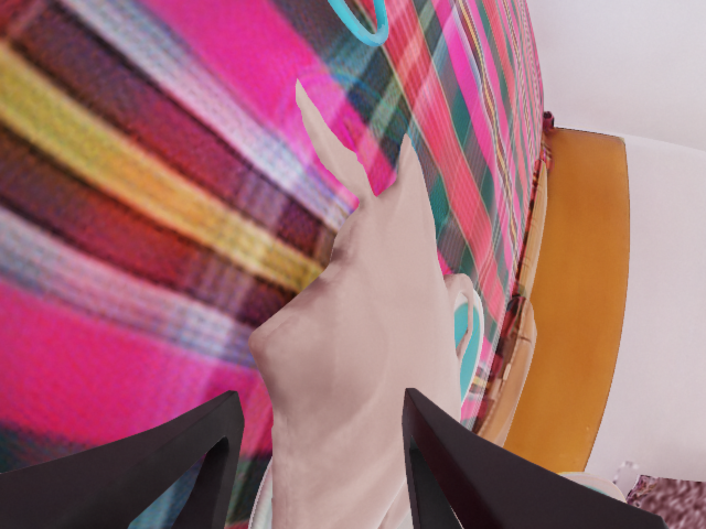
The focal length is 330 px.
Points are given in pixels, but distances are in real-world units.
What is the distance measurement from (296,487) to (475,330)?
0.280 metres

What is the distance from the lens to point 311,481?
0.085 m

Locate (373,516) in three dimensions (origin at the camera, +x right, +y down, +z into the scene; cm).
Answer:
(0.9, 10.5, 11.0)

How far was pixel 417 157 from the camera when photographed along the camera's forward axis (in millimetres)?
182

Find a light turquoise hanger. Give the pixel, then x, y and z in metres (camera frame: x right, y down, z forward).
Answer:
(381, 13), at (0.012, -0.110, 0.116)

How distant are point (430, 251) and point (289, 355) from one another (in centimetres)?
11.7

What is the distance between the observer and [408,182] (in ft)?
0.556

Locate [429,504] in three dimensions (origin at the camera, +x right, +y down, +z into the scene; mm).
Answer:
(19, 58, 64)

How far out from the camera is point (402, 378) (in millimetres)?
123

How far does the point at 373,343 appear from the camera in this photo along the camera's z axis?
0.369 ft

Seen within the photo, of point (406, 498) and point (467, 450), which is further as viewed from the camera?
point (406, 498)

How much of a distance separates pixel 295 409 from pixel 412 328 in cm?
6.7

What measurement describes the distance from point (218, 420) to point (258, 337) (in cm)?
2.6

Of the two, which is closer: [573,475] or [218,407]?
[218,407]

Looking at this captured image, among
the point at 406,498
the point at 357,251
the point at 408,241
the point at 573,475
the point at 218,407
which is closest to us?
the point at 218,407

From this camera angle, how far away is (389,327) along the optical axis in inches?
4.81

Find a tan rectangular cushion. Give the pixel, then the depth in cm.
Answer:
[531,238], 76.4 cm

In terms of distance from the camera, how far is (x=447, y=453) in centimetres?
4.8

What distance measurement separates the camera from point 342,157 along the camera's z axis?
125 millimetres

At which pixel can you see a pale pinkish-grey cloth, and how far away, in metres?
(351, 319), 0.106 metres
